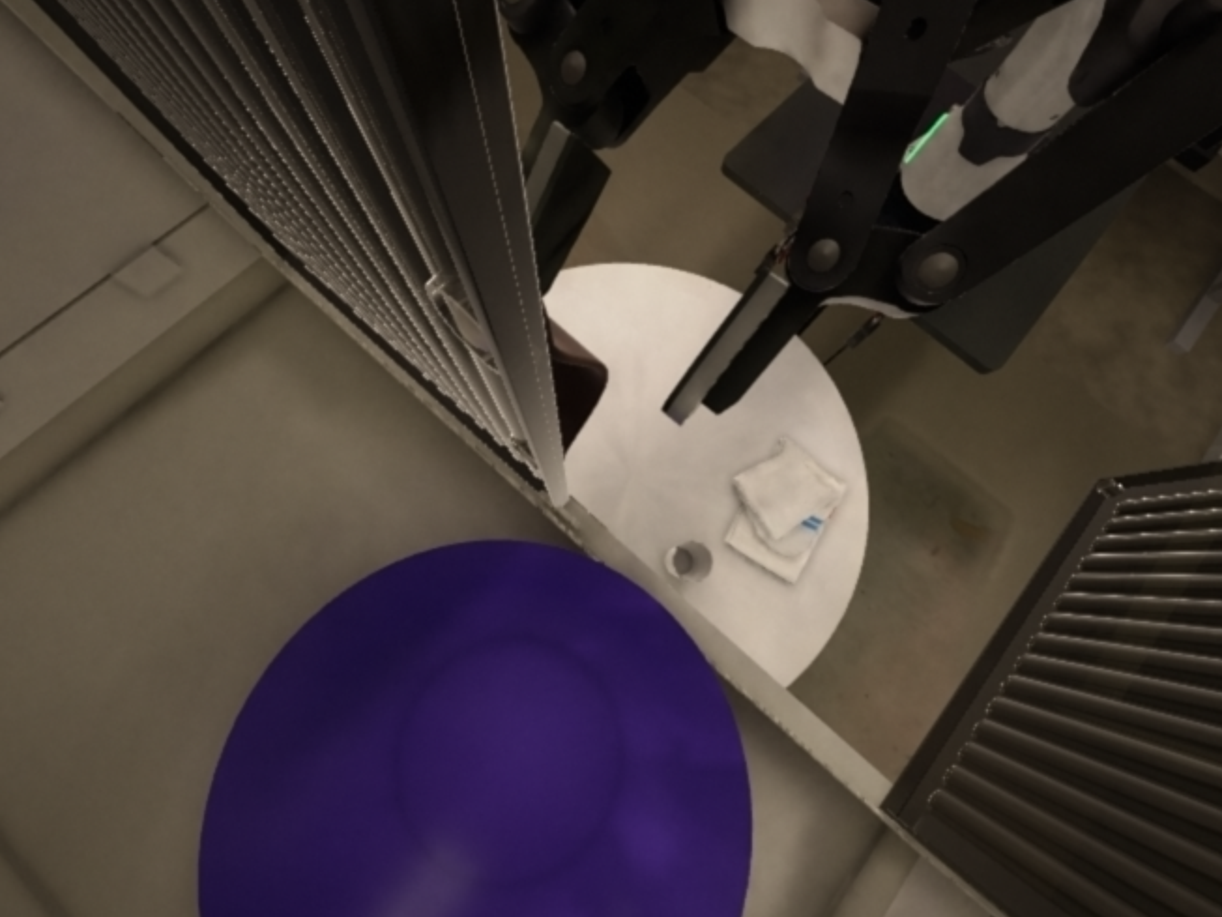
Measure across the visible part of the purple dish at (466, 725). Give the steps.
Real size ≈ 20.3 cm
Opposite edges: (198, 855), (751, 855)
Size in the image = 751 - 198 = 553 px
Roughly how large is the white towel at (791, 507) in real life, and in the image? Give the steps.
Real size ≈ 15.7 cm
Opposite edges: (754, 467), (814, 533)
Size in the image = √((814 - 754)² + (533 - 467)²) = 89 px
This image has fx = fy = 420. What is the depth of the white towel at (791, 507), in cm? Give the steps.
Depth = focal length · real size / size in the image = 420 · 15.7 / 89 = 74.1 cm
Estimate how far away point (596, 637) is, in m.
0.202
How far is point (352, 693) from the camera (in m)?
0.187
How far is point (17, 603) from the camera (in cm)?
21.3
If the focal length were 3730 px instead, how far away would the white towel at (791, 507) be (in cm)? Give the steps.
Depth = focal length · real size / size in the image = 3730 · 15.7 / 89 = 658.0 cm
